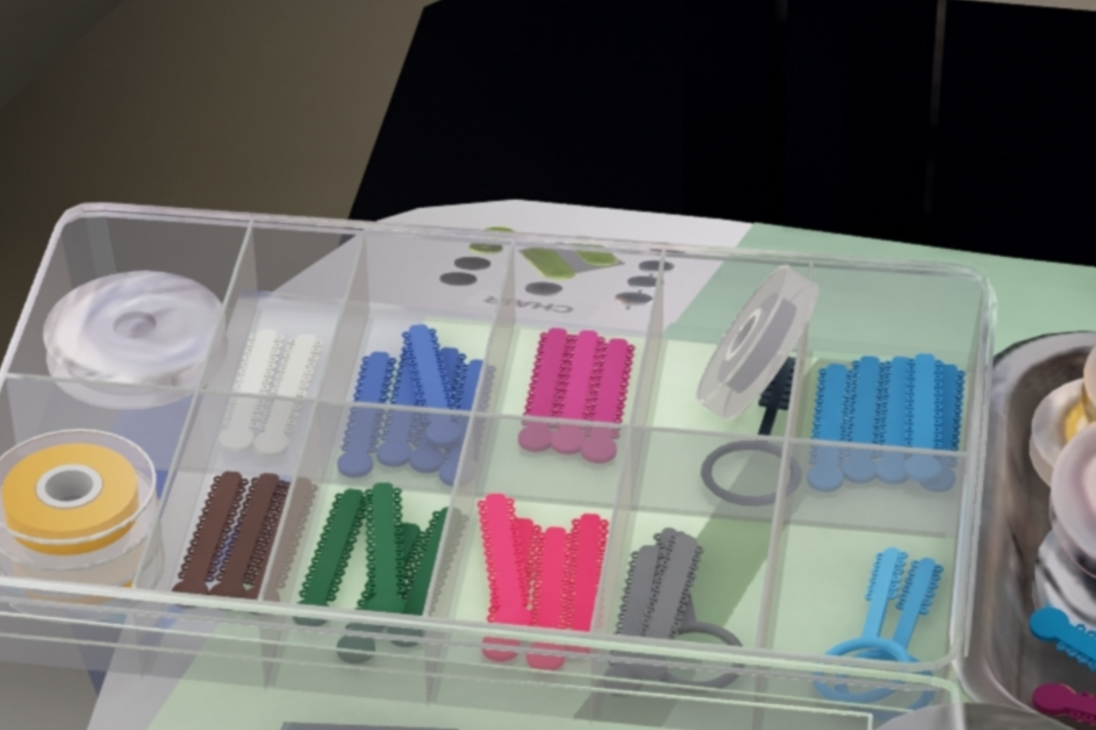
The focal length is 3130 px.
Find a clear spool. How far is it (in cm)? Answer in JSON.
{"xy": [728, 390], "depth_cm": 93.6}
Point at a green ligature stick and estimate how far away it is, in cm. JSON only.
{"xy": [380, 495], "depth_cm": 93.0}
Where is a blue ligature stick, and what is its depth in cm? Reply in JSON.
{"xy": [836, 384], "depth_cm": 96.8}
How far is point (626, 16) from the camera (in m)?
2.181
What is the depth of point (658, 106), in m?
2.109
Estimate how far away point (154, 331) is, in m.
0.989
